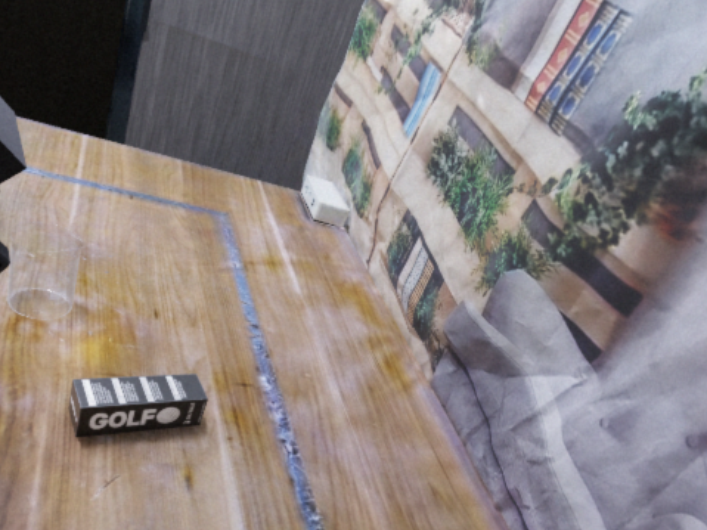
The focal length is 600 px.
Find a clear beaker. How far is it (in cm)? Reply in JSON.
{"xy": [47, 260], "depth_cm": 68.0}
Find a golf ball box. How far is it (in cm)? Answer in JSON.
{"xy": [105, 399], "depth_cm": 61.2}
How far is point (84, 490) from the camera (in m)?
0.569
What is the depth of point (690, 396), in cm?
57.2
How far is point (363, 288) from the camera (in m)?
1.134
